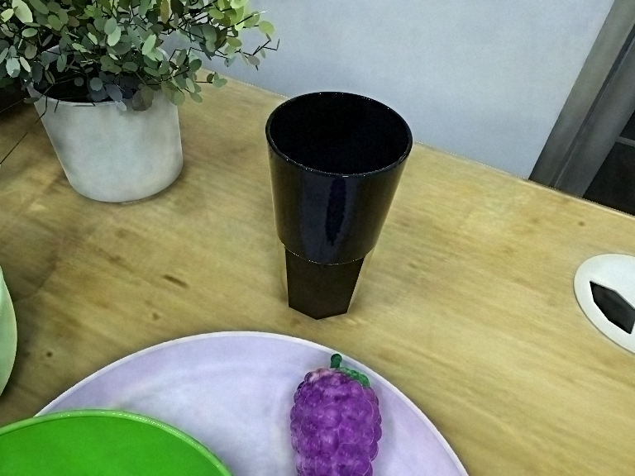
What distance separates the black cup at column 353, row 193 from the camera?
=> 22.9 cm.
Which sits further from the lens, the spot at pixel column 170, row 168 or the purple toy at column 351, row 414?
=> The spot at pixel column 170, row 168.
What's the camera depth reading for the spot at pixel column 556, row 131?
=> 45.7 cm.
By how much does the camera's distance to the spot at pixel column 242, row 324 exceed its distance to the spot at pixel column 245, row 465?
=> 6.2 cm.
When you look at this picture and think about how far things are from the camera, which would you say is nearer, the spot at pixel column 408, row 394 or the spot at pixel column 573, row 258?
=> The spot at pixel column 408, row 394.
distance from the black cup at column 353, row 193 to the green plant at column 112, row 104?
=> 18.7 cm.
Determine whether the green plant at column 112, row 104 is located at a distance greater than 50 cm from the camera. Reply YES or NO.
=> NO.
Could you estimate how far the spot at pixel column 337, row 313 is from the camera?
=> 32.0 cm.
